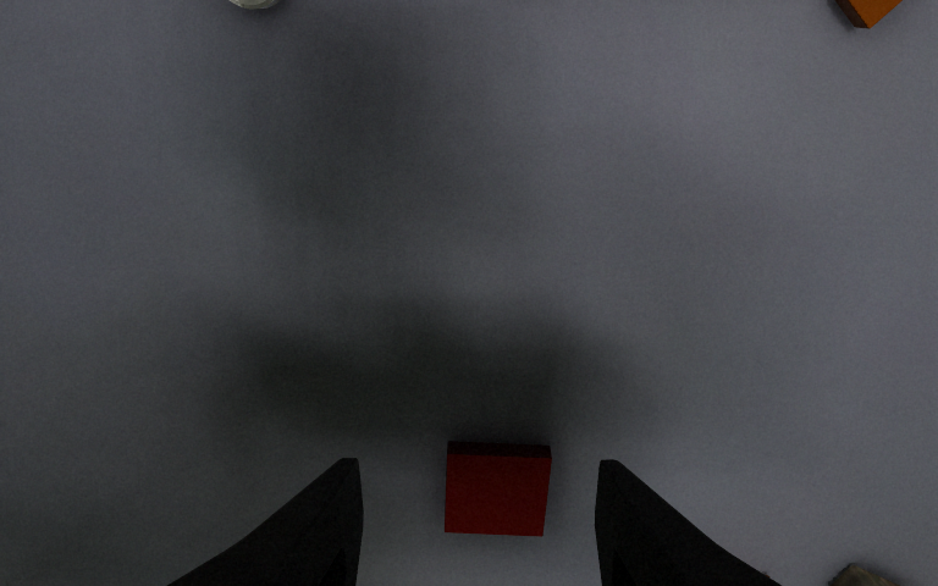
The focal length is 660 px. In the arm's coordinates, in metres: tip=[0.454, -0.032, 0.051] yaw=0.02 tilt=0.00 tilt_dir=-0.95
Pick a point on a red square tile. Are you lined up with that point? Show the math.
Red square tile: at (486, 471)
Where the gripper would land: (478, 353)
Error right in the image ≈ 0.001 m
Error up in the image ≈ -0.031 m
Image right, in the arm's axes = (cos(yaw), sin(yaw)) = (cos(0.02), sin(0.02)) = (1.000, 0.020)
Image up, in the arm's axes = (-sin(yaw), cos(yaw)) = (-0.020, 1.000)
Move = error right · image right + error up · image up = 0.001 · (1.000, 0.020) + (-0.031) · (-0.020, 1.000) = (0.002, -0.031) m
New position = tip + move = (0.454, -0.032) + (0.002, -0.031) = (0.456, -0.063) m
Length of the move = √(0.002² + (-0.031)²) = 0.031 m
Lined up (within 0.02 m)? 0.031 ≥ 0.02, so no
